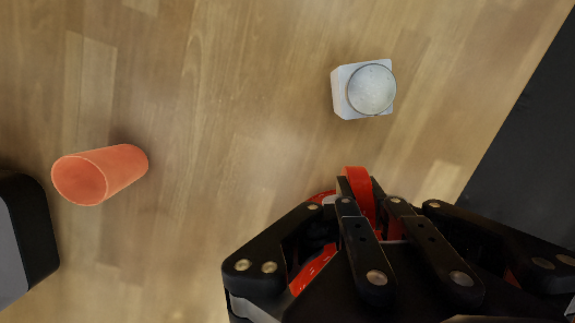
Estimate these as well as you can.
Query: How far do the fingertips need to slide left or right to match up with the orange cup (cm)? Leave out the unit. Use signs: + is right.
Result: -21.8
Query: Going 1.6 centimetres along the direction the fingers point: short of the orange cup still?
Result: yes
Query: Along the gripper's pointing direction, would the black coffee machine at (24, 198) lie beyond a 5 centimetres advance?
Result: no
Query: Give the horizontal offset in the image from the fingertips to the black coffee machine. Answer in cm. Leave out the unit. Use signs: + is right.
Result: -29.1
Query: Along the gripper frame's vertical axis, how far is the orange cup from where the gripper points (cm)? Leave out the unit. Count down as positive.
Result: -0.6
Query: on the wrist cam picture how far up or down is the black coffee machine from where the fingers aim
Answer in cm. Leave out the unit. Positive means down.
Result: +2.3
